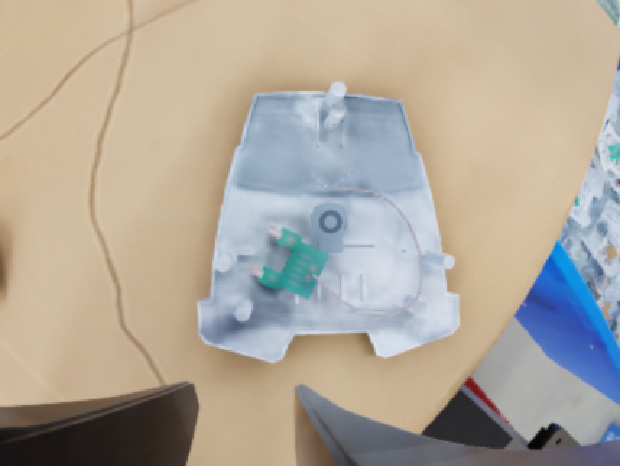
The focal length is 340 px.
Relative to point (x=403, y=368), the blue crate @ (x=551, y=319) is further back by 22.9 cm.
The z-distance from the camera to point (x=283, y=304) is 13.7 cm.
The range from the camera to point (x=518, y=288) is 15.8 cm.
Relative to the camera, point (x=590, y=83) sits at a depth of 16.4 cm.
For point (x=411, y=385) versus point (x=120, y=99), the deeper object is point (x=411, y=385).
